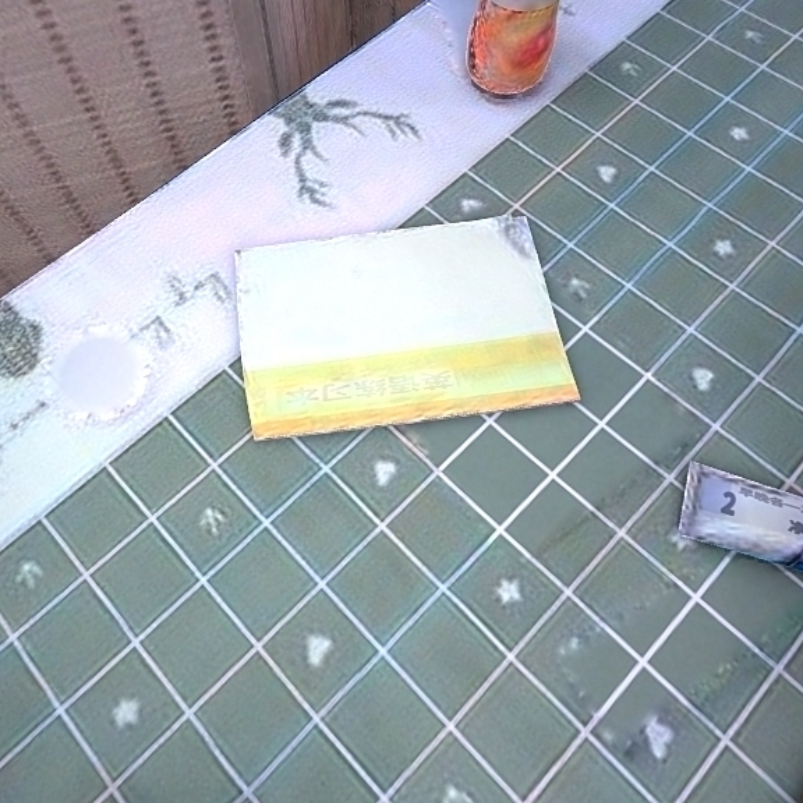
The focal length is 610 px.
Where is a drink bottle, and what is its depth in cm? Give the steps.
Position in the image: (506, 29)
Edge pixels: (467, 46), (553, 46)
Size in pixels = 553 - 467 = 86 px
Actual size ≈ 6.4 cm
Depth = focal length · actual size / size in pixels = 610 · 6.4 / 86 = 45.4 cm
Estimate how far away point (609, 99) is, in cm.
48.6
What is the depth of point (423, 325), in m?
0.408
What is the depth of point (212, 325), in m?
0.420
